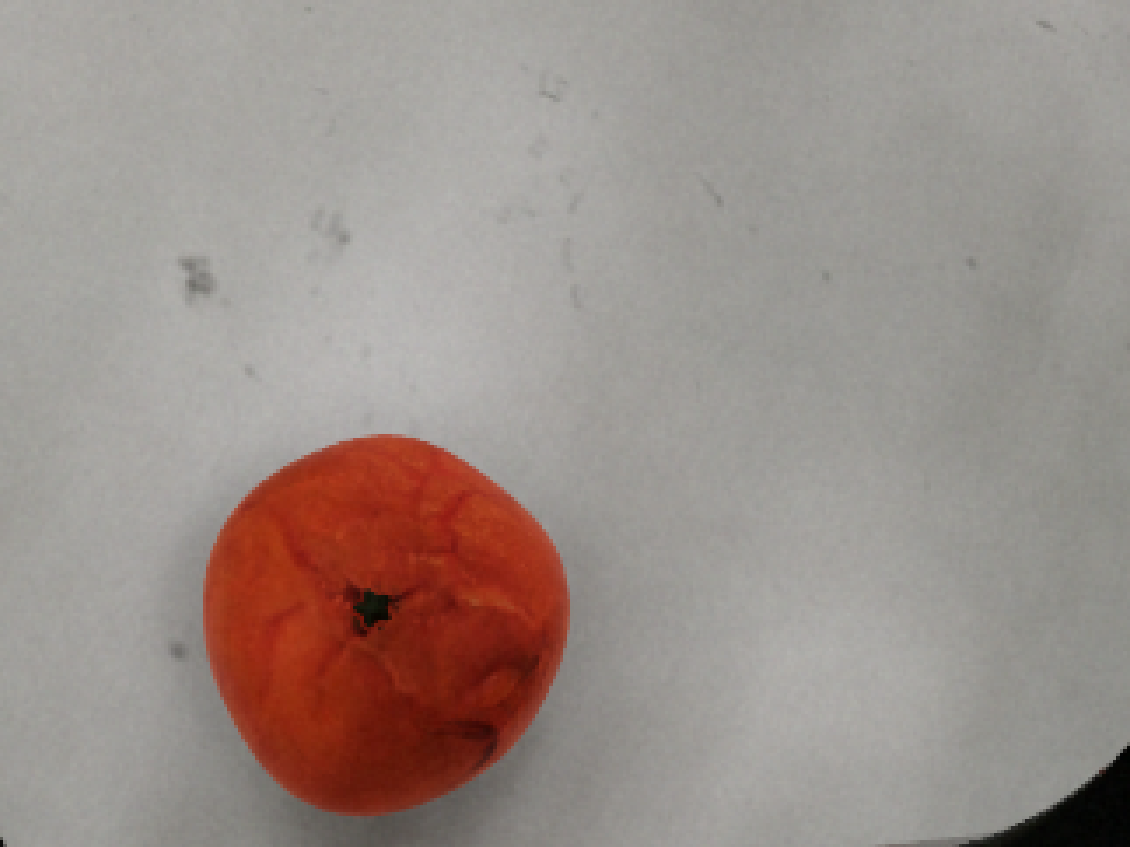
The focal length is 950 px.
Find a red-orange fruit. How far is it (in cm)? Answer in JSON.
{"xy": [341, 659], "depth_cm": 13.6}
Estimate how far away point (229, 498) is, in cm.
21.1
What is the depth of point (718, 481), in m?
0.212
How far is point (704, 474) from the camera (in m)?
0.212
